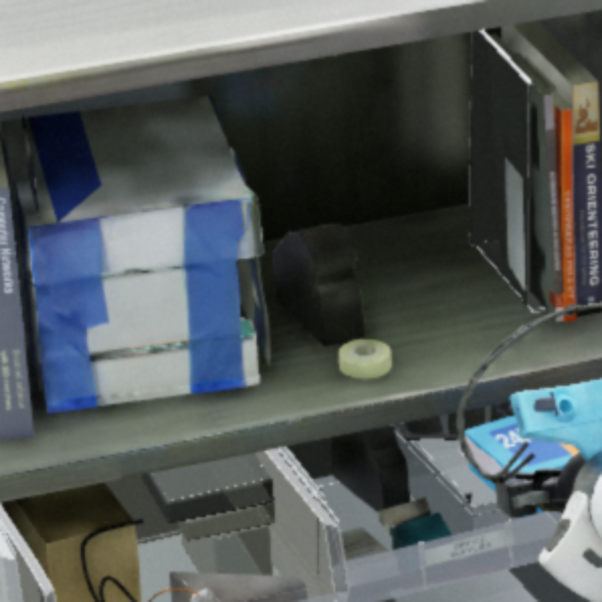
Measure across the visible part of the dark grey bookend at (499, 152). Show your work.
Physical size ≈ 23.0 cm
Endpoints: (493, 40), (508, 284)
Size in pixels = sqrt((508 - 493)^2 + (284 - 40)^2) = 244 px
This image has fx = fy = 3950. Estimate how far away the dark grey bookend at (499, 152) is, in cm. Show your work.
Distance from the camera = focal length * physical size / size in pixels = 3950 * 23.0 / 244 = 372.3 cm
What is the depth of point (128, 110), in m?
3.643
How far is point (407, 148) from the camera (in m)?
3.807
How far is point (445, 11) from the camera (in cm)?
334.0
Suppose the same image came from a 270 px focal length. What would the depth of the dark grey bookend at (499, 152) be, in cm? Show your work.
Distance from the camera = focal length * physical size / size in pixels = 270 * 23.0 / 244 = 25.5 cm
